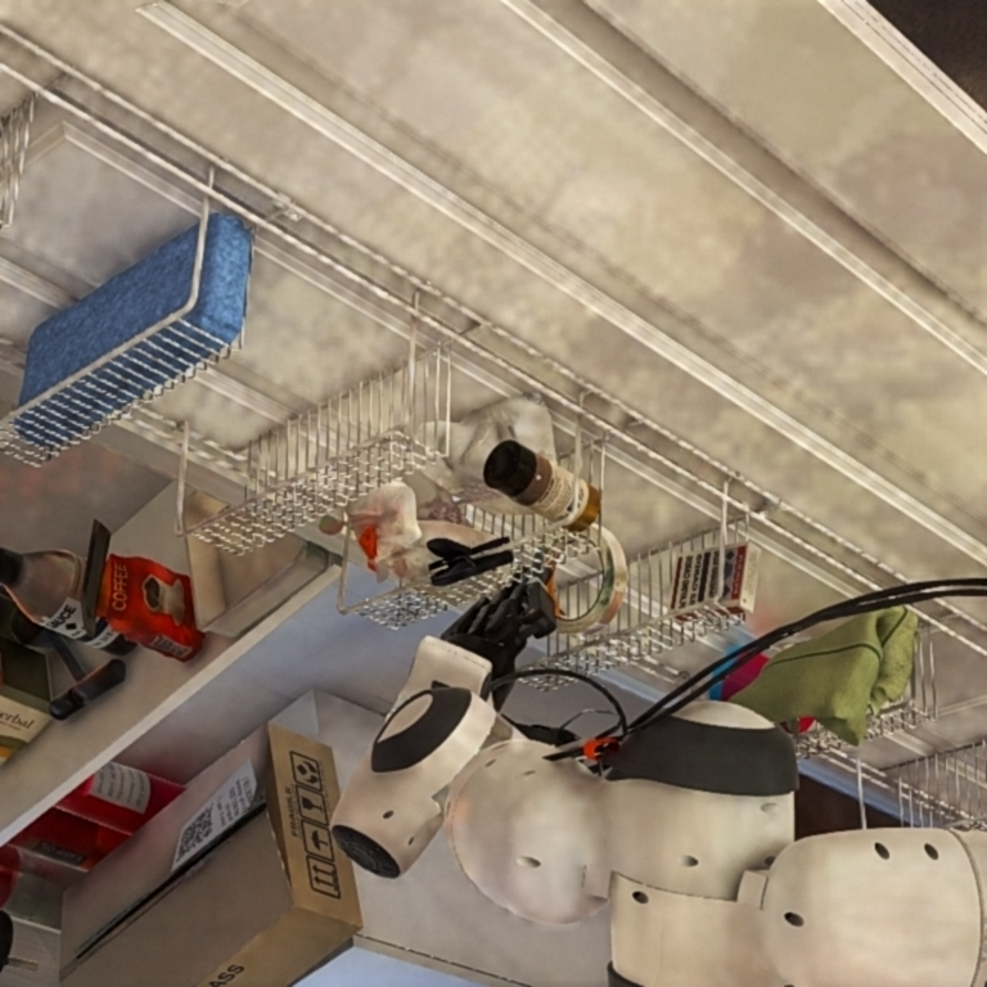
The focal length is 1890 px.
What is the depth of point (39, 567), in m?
2.10
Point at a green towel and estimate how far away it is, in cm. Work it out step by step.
Pixel: (797, 675)
Edge pixels: (787, 727), (909, 610)
Apparent span = √((909 − 787)² + (727 − 610)²) = 169 px
True span ≈ 17.5 cm
Depth = focal length × true span / apparent span = 1890 × 17.5 / 169 = 195.7 cm
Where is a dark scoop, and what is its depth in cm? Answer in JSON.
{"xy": [59, 710], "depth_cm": 220.2}
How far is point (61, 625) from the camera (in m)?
2.12
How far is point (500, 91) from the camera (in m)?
1.28
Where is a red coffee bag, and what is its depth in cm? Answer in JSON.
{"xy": [135, 595], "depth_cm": 202.5}
